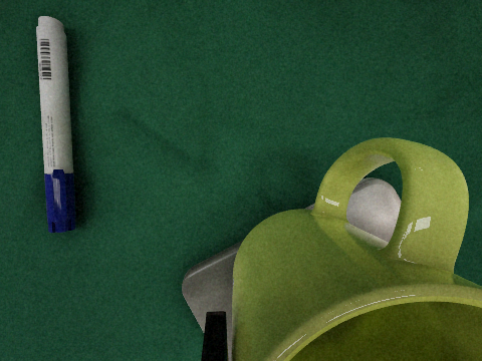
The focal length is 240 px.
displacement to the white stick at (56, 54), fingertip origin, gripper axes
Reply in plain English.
Expressed in the hand's own frame, the displacement to the white stick at (56, 54) is 107 mm to the left, 110 mm up and 92 mm forward.
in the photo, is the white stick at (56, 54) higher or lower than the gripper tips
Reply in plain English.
The white stick at (56, 54) is higher in the photo.
